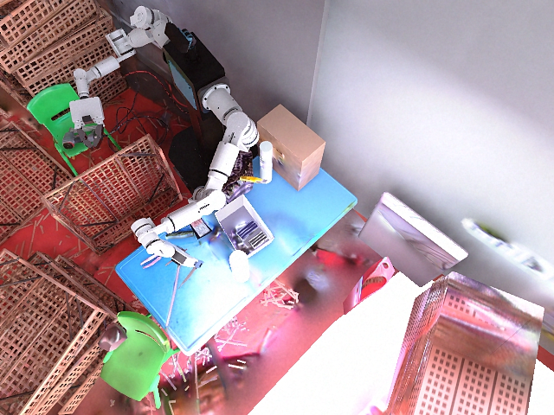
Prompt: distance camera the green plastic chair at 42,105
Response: 2.58 metres

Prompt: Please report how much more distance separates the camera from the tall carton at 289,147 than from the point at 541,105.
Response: 0.68 metres

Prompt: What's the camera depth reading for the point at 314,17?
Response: 1.71 metres

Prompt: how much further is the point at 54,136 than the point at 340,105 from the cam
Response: 0.59 metres

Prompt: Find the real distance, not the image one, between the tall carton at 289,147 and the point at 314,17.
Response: 0.61 metres

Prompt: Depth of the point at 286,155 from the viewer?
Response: 2.12 metres

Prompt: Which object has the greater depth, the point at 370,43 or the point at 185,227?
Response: The point at 185,227

